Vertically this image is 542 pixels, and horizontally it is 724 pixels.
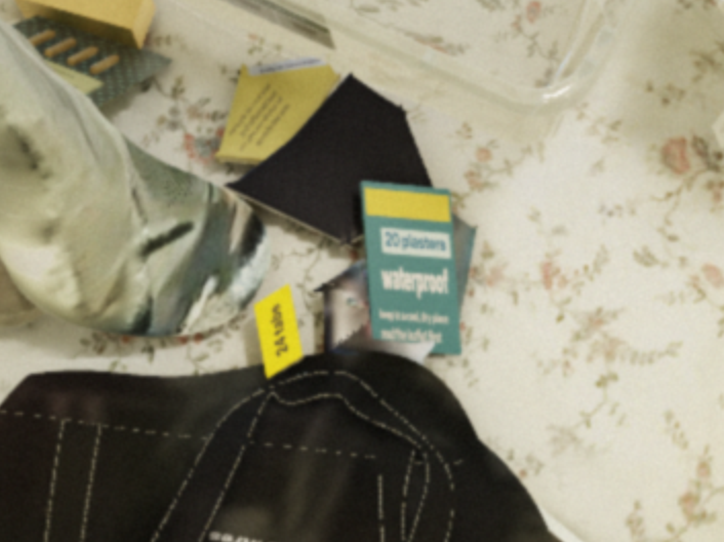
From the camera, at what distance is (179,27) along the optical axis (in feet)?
3.87

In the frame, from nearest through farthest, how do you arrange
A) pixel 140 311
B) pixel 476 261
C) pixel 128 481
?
1. pixel 128 481
2. pixel 140 311
3. pixel 476 261

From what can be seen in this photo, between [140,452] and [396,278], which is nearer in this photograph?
[140,452]

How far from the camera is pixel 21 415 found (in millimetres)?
993

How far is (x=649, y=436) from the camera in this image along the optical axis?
41.90 inches

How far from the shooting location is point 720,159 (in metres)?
1.13

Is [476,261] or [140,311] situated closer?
[140,311]

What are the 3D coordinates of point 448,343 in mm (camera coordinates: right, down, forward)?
(71, 60, 1079)

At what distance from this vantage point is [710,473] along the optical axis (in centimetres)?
105.6

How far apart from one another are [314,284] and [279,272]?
3.2 cm

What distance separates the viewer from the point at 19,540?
36.06 inches

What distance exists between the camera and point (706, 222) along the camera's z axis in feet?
3.66

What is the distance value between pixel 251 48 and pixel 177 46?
68mm

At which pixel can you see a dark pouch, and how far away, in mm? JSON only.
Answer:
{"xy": [331, 148], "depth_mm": 1103}

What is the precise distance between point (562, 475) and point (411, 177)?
27.4cm

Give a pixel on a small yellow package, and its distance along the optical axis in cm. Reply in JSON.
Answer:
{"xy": [126, 21], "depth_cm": 112.6}

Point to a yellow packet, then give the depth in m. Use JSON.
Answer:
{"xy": [284, 97], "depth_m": 1.121}

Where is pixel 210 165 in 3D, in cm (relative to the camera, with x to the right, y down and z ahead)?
(-13.4, -9.3, 114.1)

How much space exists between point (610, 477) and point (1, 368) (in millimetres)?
510

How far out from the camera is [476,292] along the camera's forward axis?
110.4 centimetres
